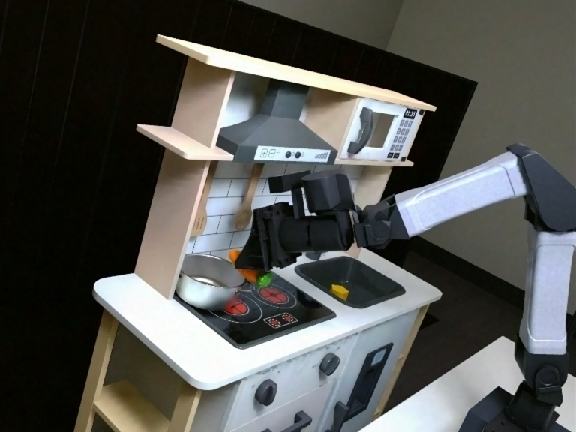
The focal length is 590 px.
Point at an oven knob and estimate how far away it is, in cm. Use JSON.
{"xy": [325, 364], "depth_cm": 105.5}
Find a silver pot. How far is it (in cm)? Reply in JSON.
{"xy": [217, 290], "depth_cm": 94.7}
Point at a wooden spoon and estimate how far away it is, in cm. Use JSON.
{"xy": [239, 221], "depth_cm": 110.8}
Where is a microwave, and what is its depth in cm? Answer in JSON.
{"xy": [386, 134], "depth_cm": 125.2}
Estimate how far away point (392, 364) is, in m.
1.38
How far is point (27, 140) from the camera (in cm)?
158.9
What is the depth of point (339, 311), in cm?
112.9
